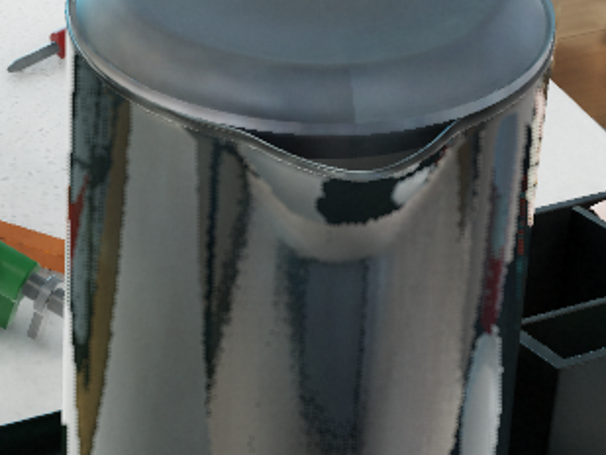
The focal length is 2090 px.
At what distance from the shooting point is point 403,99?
0.519 m

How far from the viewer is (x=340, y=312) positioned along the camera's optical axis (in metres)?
0.546

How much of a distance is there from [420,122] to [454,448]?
11.7 cm

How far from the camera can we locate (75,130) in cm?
56.3

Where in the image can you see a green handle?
(12, 277)

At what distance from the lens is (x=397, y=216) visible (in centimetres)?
53.1

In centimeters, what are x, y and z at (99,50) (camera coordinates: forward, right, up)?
(54.0, -5.3, 4.6)

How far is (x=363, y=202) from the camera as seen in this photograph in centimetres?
51.8

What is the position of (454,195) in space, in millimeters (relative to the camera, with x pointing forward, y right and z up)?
(538, 39, 8)

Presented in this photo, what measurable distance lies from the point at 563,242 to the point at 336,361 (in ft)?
0.918

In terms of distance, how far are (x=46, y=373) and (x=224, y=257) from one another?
291 millimetres

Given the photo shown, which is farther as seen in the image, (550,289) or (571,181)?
(571,181)

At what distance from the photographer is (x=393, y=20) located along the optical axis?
0.544 m

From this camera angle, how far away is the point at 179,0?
54.7 centimetres

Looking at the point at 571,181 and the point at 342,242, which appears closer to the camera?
the point at 342,242

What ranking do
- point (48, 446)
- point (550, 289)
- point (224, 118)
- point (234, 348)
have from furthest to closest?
1. point (550, 289)
2. point (48, 446)
3. point (234, 348)
4. point (224, 118)

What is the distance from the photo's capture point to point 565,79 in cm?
270.7

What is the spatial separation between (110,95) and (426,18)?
0.085m
